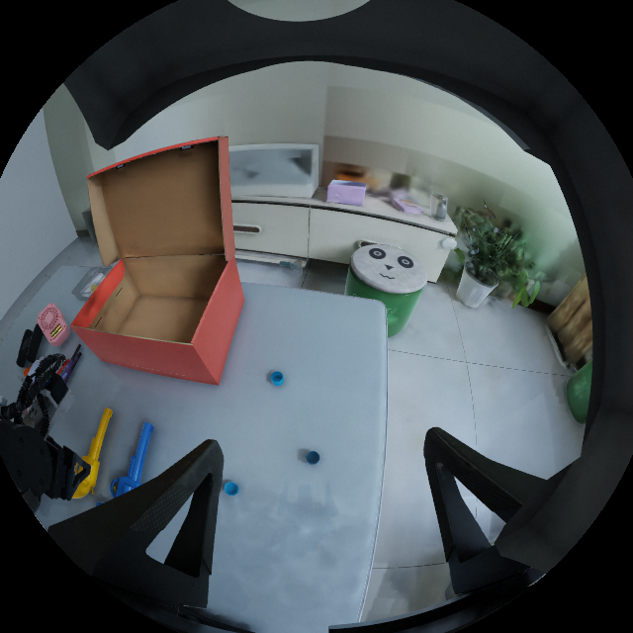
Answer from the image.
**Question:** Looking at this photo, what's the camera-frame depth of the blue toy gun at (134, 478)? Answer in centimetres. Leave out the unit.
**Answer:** 21.3

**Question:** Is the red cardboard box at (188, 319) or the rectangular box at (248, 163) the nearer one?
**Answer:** red cardboard box

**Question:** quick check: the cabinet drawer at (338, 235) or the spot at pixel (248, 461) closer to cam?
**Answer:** spot at pixel (248, 461)

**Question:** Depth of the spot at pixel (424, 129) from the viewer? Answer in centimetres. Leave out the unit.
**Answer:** 72.0

